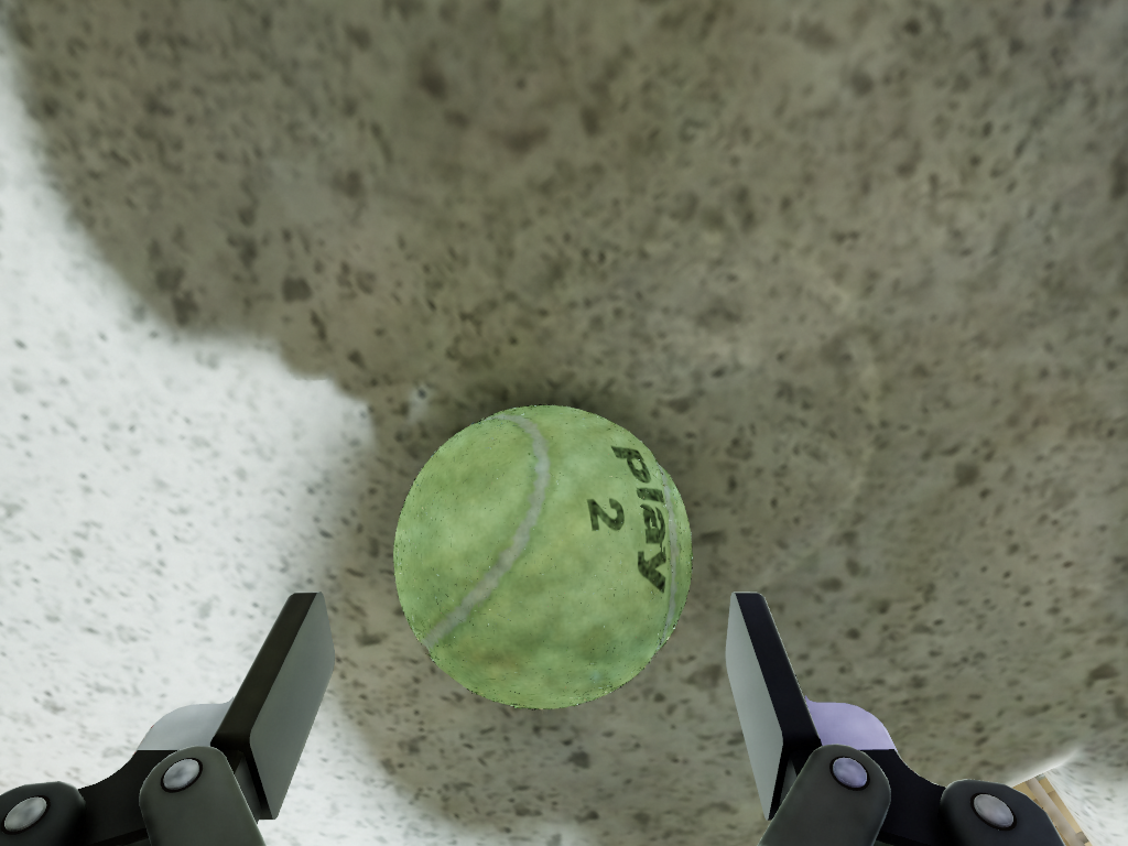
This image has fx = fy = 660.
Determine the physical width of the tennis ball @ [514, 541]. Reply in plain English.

To fit around the tennis ball @ [514, 541], the fingers should spread 6.0 centimeters.

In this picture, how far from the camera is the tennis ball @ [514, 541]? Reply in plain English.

Relative to the camera, the tennis ball @ [514, 541] sits at a depth of 11.9 centimeters.

